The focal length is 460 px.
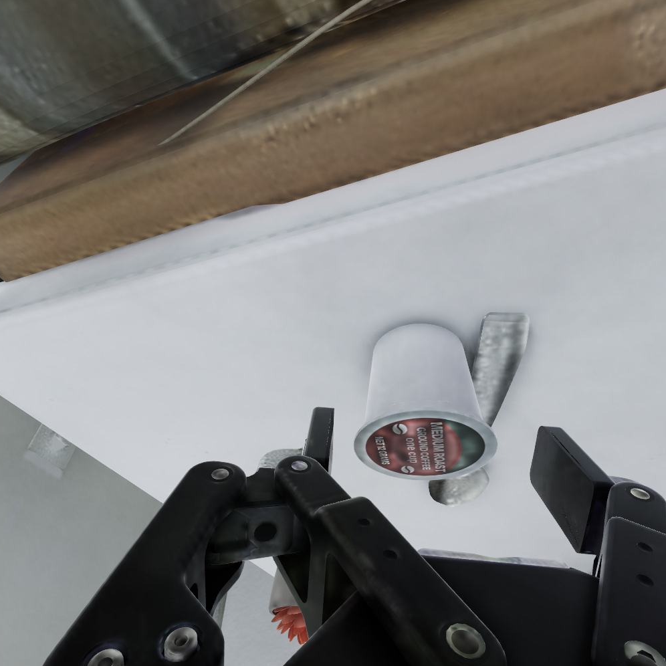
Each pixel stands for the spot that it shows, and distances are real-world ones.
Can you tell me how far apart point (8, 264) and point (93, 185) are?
7.2cm

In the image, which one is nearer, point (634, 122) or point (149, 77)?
point (634, 122)

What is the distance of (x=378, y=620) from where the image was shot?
7.4 cm

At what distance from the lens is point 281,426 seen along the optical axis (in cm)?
24.4

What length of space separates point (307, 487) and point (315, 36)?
13.7cm

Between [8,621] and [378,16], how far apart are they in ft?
2.537

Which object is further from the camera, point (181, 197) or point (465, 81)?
point (181, 197)

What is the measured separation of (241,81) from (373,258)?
10.7cm

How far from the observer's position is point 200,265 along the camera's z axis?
0.168m

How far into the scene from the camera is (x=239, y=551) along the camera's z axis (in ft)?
0.360

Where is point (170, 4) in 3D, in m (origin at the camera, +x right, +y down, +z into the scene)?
(-0.052, -0.105, 0.148)

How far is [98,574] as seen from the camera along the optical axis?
0.728 meters

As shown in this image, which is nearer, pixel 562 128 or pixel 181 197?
pixel 562 128

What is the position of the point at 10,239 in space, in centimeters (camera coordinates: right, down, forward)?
(-14.5, -4.2, 20.7)

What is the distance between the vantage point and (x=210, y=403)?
23.2 cm

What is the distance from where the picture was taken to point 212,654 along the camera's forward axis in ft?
0.216

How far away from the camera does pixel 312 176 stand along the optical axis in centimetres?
17.6
